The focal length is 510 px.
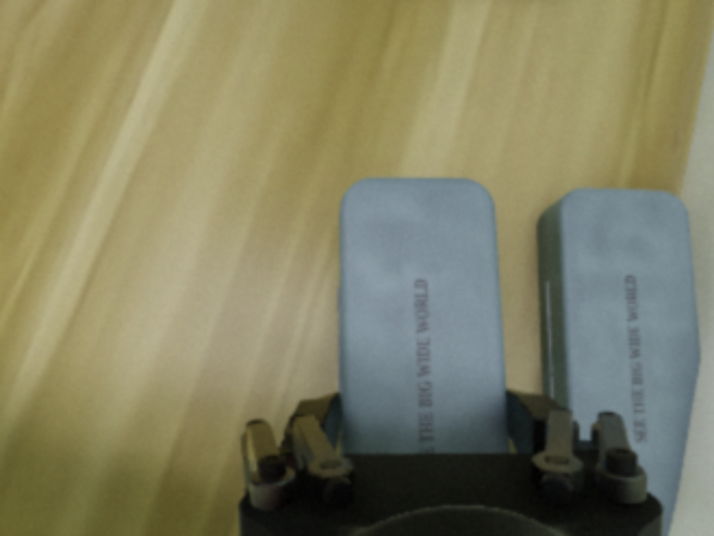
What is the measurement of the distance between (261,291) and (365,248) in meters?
0.080

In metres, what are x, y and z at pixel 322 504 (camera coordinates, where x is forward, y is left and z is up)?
(0.111, 0.007, -0.052)

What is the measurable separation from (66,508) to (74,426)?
38 millimetres

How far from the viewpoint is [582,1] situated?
0.998ft

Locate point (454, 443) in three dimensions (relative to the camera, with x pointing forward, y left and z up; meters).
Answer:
(0.196, -0.039, -0.069)

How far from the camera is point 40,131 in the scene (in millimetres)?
277

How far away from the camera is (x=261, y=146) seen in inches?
11.02

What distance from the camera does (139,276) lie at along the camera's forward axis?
10.42 inches

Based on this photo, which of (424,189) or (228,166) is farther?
(228,166)

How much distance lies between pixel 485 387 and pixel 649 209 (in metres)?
0.128

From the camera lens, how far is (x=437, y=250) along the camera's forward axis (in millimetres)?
210

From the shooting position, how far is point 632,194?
0.810 feet

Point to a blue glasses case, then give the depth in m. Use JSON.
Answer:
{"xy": [448, 335], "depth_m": 0.204}

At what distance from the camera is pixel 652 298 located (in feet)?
0.778

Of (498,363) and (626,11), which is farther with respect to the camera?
(626,11)

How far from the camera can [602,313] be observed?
9.25 inches

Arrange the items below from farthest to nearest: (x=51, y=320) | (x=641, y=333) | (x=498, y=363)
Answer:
(x=51, y=320), (x=641, y=333), (x=498, y=363)

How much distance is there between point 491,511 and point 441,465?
45 millimetres
